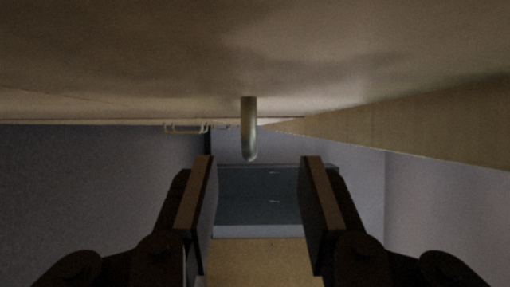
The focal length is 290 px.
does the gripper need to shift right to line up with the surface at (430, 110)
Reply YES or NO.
YES.
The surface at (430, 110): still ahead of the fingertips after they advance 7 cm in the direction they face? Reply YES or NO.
NO.
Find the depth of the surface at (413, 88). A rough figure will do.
11 cm.
